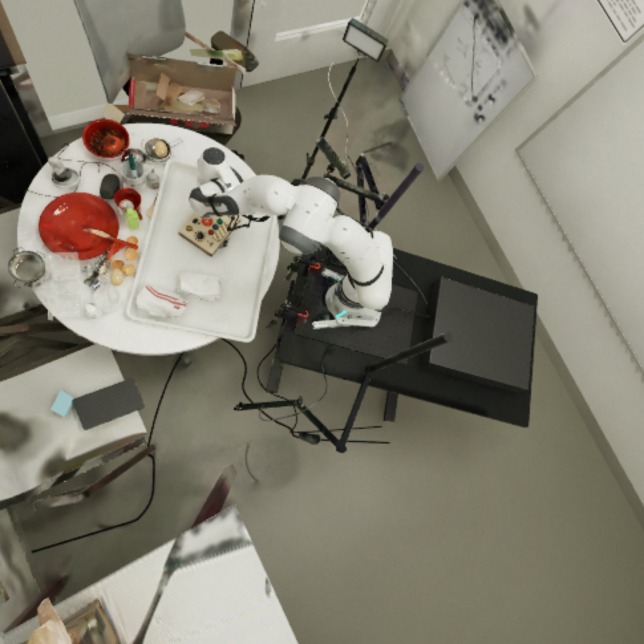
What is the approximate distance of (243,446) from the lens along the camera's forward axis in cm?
242.3

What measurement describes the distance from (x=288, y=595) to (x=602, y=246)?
224.2 cm

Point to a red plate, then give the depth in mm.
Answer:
[63, 225], 1733 mm

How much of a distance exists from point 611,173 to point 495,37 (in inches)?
34.73

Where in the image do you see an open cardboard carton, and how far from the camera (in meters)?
[214, 120], 2.111 meters

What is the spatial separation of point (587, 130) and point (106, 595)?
102.95 inches

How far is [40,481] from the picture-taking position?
69.92 inches

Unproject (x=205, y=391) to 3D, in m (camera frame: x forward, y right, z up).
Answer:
(2.439, -0.577, -0.341)

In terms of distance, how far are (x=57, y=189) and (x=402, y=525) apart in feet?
7.156

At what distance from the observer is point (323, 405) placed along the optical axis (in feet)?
8.450

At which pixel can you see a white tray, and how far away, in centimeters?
[247,254], 188.7 centimeters

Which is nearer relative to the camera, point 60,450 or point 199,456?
point 60,450

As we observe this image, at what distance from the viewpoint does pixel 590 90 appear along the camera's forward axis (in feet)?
6.989

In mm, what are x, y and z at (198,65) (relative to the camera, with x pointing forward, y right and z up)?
(2054, -518, 1075)

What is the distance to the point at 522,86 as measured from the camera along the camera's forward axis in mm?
2364

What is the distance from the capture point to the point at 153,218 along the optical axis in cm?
179.7

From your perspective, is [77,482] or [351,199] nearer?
[77,482]

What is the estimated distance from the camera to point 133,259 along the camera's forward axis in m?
1.766

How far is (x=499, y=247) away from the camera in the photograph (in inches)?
118.27

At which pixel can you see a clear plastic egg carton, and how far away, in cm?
[64,280], 166.1 cm

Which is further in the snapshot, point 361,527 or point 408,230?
point 408,230
